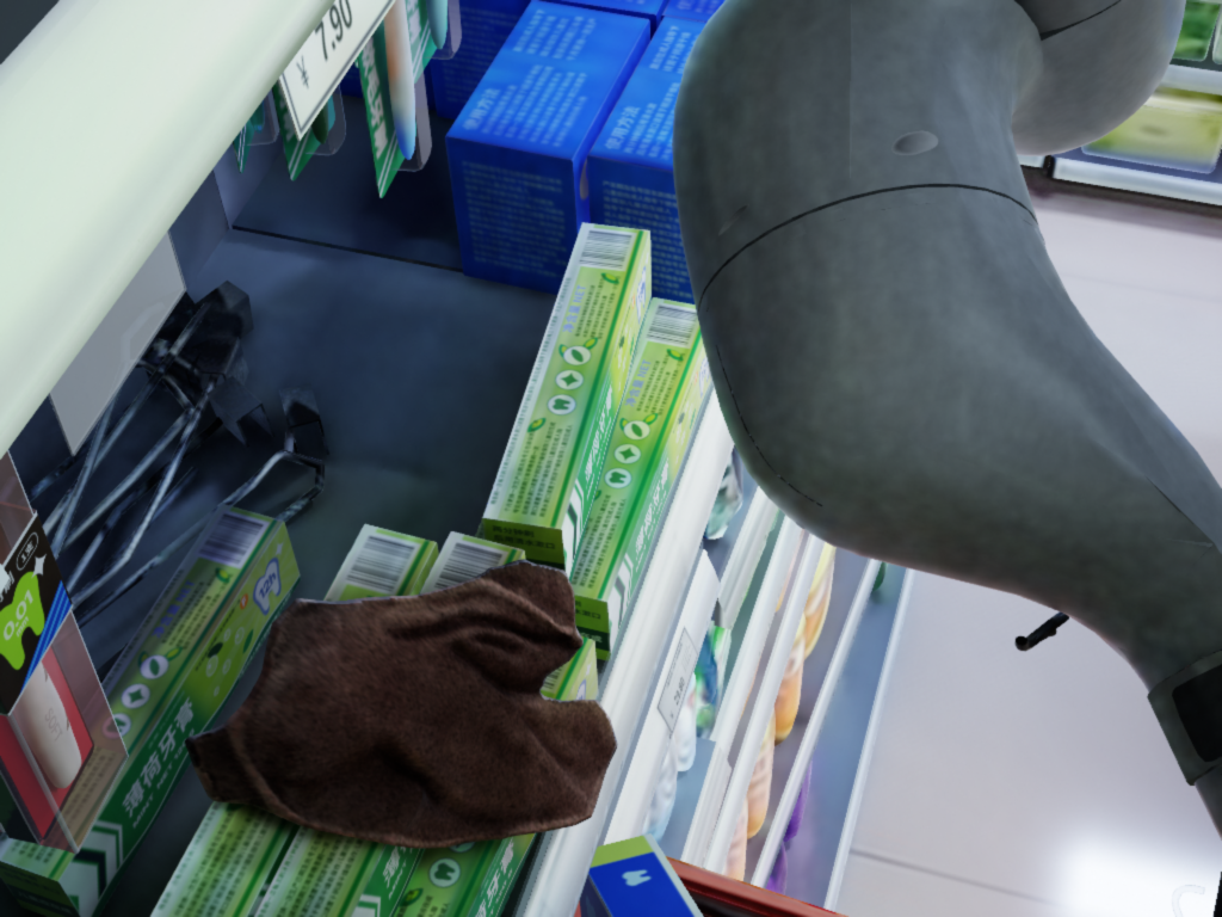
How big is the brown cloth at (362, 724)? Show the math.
True span: about 13.6 cm
Edge pixels: (189, 755), (542, 693)
Span in the image = sqrt((542 - 189)^2 + (755 - 693)^2) = 358 px
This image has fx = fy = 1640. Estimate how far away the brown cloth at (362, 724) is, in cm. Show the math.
Distance = focal length * true span / span in the image = 1640 * 13.6 / 358 = 62.3 cm
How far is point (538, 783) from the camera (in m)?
0.640
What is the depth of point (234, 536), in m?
0.735
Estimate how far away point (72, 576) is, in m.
0.766
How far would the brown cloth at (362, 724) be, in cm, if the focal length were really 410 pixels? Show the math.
Distance = focal length * true span / span in the image = 410 * 13.6 / 358 = 15.6 cm
